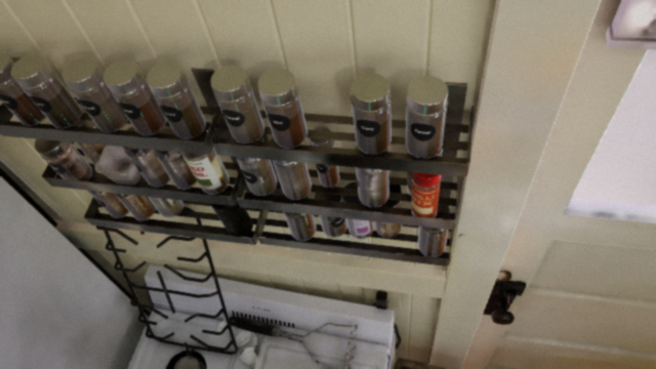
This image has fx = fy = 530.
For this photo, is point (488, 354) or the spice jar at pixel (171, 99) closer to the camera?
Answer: The spice jar at pixel (171, 99)
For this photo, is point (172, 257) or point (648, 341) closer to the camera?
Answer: Point (172, 257)
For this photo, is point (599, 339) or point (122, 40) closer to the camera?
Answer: Point (122, 40)
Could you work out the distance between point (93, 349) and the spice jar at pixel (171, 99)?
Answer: 0.83 metres
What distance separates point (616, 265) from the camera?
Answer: 1.13 metres
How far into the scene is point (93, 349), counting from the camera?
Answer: 1.21 metres
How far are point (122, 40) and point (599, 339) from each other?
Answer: 1.46 metres
